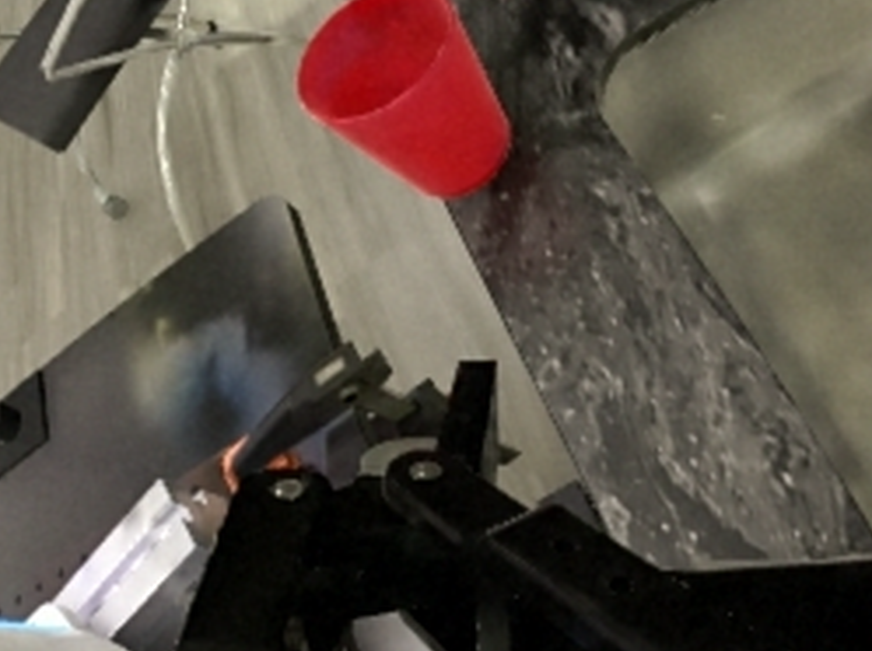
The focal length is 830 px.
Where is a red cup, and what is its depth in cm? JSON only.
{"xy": [450, 141], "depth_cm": 35.0}
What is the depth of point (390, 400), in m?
0.432
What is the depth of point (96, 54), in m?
1.294
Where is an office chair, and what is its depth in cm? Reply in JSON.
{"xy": [89, 54], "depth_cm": 130.5}
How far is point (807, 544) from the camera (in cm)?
27.9
